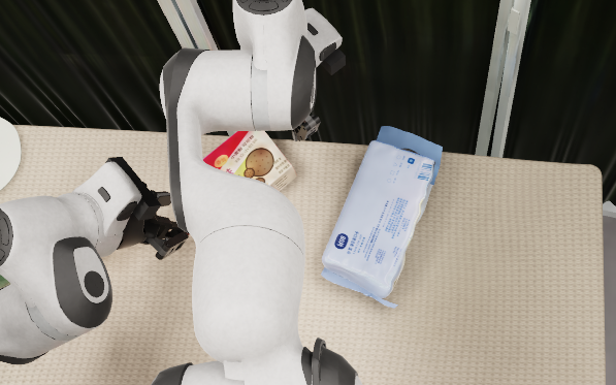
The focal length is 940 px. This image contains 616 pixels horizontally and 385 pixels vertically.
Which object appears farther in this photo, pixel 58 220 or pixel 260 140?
pixel 260 140

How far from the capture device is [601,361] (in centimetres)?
129.9

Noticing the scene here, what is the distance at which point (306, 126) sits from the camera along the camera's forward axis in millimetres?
1282

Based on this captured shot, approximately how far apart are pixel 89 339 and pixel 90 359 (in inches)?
1.22

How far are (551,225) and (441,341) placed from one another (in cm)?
23.5

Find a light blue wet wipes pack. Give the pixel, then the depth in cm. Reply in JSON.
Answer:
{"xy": [388, 232], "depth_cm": 132.4}

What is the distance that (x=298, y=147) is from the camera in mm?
1455

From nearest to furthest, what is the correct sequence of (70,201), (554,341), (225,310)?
(225,310) → (70,201) → (554,341)

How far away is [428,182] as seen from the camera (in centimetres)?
134.5

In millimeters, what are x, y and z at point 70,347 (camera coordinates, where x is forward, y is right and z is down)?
(1390, -352, 230)

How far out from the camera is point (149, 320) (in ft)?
4.561

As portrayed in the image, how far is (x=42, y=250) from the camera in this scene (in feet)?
3.565

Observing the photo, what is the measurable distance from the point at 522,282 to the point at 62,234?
25.52 inches

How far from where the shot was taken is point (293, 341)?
0.885 meters

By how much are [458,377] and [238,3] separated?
605 mm

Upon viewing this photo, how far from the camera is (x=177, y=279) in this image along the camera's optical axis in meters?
1.406

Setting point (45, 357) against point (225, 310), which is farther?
point (45, 357)

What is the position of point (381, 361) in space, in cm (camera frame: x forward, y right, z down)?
(133.2, 10.4, 24.0)
